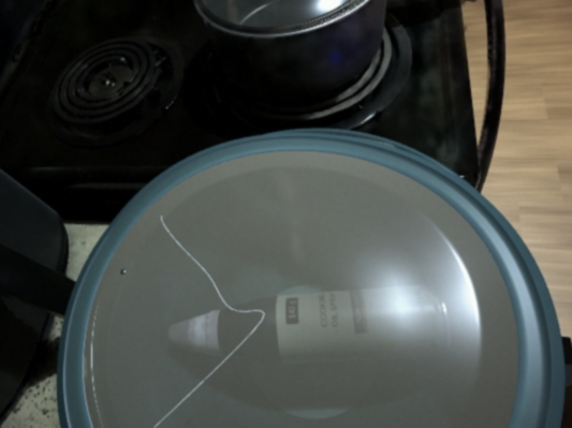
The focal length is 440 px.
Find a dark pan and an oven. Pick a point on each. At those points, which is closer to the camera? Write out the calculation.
Dark pan: at (345, 58), depth ≈ 42.5 cm
Oven: at (495, 57), depth ≈ 52.9 cm
Comparison: 42.5 < 52.9
Closer: dark pan
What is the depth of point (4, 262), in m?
0.342
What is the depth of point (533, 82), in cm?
149.2
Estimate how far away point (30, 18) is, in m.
0.642
